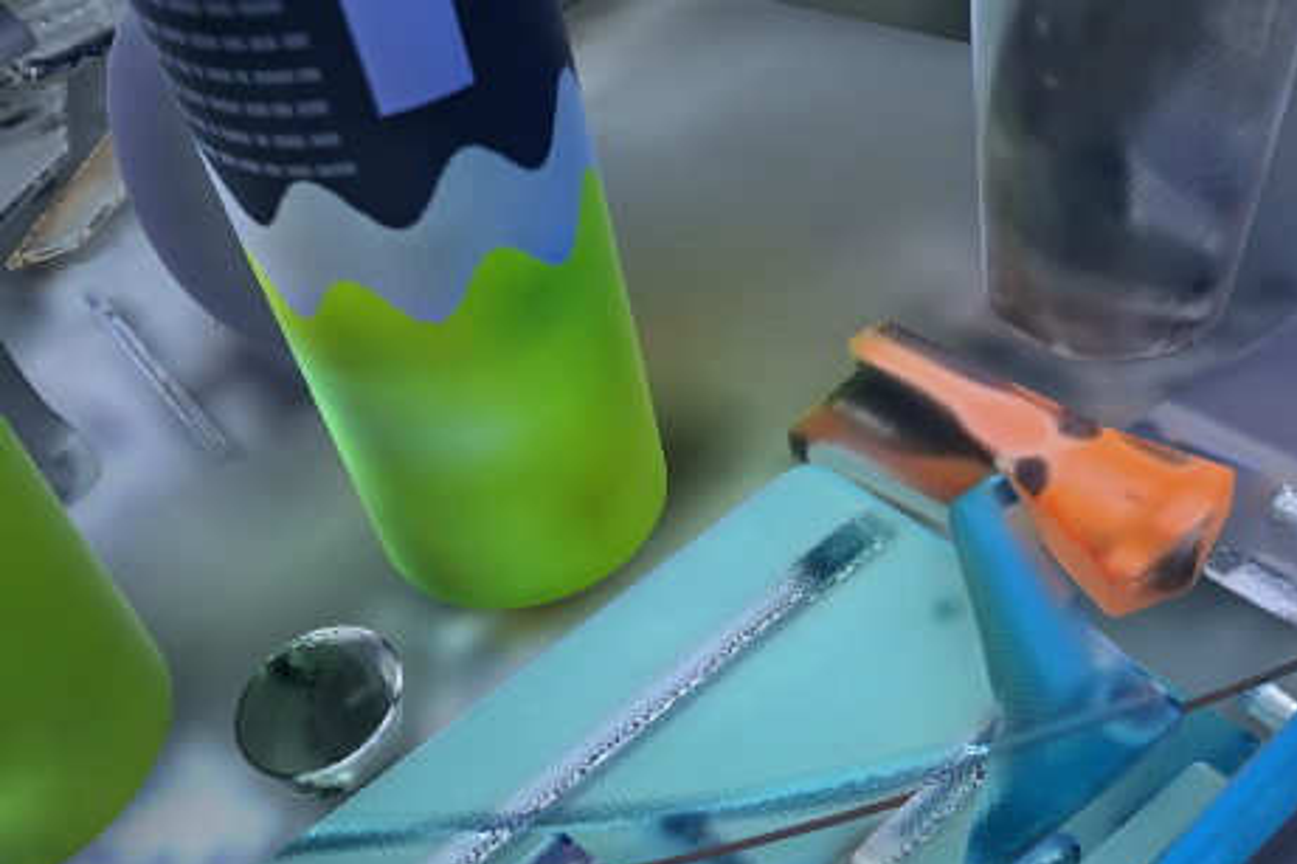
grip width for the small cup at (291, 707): 31 millimeters
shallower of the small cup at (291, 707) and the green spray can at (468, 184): the green spray can
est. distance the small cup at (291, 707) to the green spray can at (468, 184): 111 millimeters
